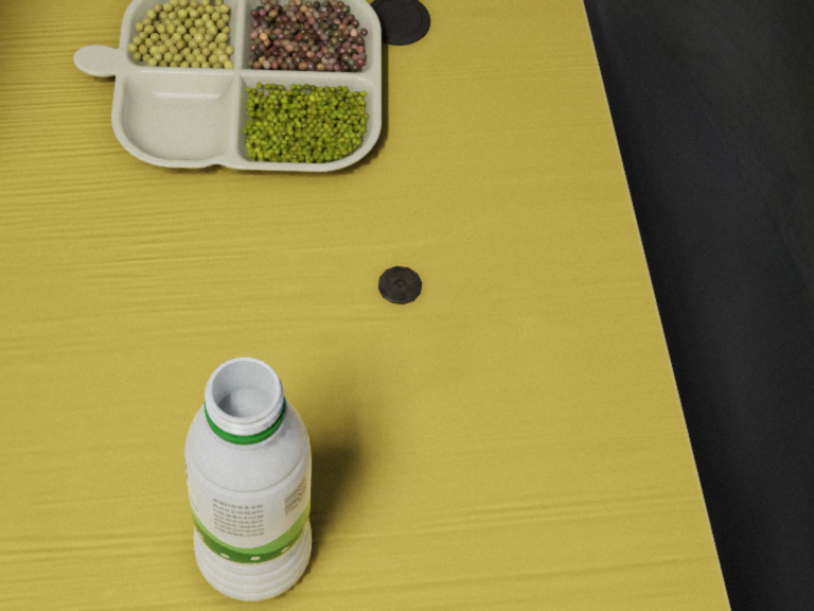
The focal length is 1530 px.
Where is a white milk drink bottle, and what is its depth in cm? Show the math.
Location: (251, 461)
Edge pixels: (186, 479), (310, 479)
Span in the image = 310 - 186 = 124 px
Actual span ~ 5.9 cm
Distance from the camera = focal length * actual span / span in the image = 1530 * 5.9 / 124 = 72.8 cm
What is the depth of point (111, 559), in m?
0.835
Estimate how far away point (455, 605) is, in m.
0.834
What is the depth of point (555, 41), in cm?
104.8
